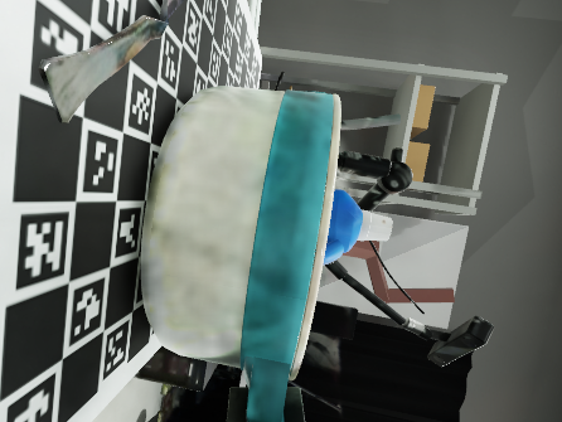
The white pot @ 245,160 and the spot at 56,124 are 5 cm apart.
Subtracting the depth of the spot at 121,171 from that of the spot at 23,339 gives -3 cm.
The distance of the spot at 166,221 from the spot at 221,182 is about 2 cm.
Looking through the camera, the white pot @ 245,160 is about 12 cm away.
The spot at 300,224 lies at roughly 11 cm from the camera.
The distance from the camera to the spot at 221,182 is 11 cm.
